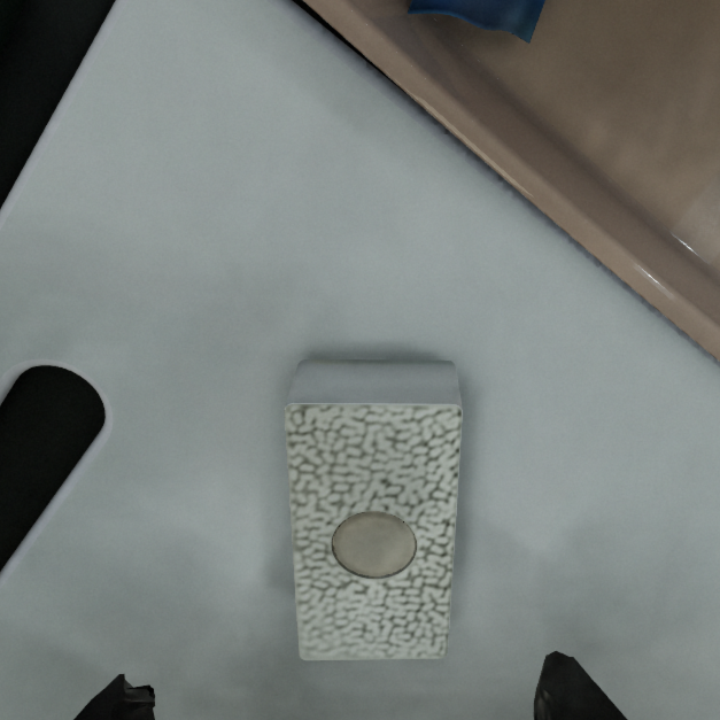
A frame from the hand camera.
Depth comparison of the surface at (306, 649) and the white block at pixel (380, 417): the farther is the surface at (306, 649).
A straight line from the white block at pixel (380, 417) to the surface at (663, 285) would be 6.5 centimeters long.
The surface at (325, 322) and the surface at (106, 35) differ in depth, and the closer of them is the surface at (106, 35).
